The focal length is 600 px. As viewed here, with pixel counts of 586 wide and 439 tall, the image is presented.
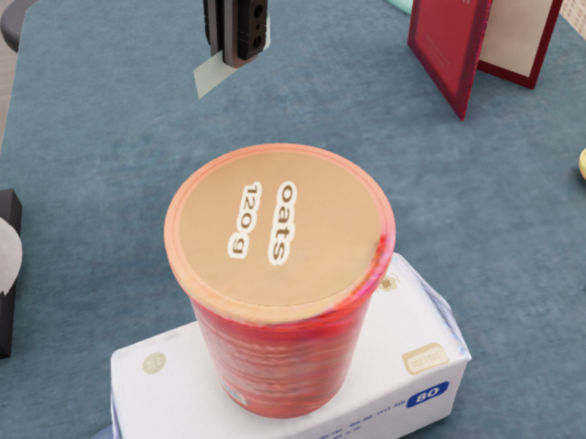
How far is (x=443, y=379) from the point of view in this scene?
14.72 inches

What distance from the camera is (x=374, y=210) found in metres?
0.277

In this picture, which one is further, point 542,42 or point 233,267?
point 542,42

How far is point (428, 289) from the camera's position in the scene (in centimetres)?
39.8

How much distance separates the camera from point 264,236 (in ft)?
0.876

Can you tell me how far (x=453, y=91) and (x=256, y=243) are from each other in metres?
0.462

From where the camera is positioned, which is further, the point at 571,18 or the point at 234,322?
the point at 571,18

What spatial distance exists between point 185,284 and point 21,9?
4.426ft

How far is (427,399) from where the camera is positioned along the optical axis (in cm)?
38.8

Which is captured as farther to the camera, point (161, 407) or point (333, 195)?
point (161, 407)

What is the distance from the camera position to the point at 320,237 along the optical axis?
267 mm

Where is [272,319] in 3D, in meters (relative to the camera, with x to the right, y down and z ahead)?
(-0.008, 0.040, 0.239)

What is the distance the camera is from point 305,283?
0.823ft

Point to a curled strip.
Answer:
(205, 78)

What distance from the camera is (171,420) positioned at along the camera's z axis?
0.343 m

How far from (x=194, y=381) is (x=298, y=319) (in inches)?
5.70

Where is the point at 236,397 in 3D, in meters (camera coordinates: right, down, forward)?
(-0.032, 0.100, 0.335)

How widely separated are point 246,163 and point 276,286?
0.248 feet
